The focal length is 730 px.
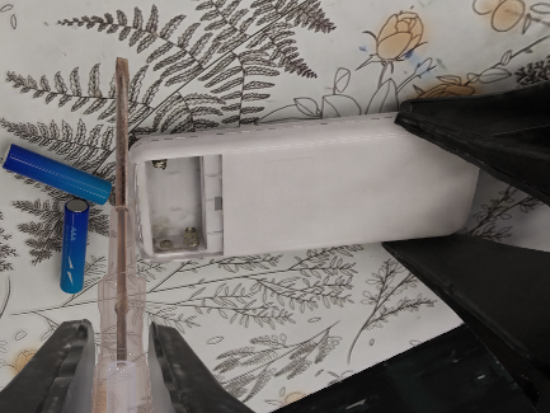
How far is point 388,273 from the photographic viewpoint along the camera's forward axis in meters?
0.348

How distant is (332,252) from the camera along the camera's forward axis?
33.4 centimetres

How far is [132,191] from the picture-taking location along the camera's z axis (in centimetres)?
28.3

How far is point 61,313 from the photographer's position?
32.5 centimetres

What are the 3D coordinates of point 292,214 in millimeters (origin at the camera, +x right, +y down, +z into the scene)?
(6, 3, 295)

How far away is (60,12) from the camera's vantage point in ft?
0.806

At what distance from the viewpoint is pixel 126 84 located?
0.567 feet

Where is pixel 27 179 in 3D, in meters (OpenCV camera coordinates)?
(-0.098, -0.010, 0.281)

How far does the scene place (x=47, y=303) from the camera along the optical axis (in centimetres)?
32.0

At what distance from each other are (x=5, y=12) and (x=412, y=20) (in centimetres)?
14.6

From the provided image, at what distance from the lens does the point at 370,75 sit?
0.287m

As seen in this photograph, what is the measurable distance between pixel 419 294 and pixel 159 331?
24.0cm

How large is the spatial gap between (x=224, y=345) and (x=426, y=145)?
136 mm
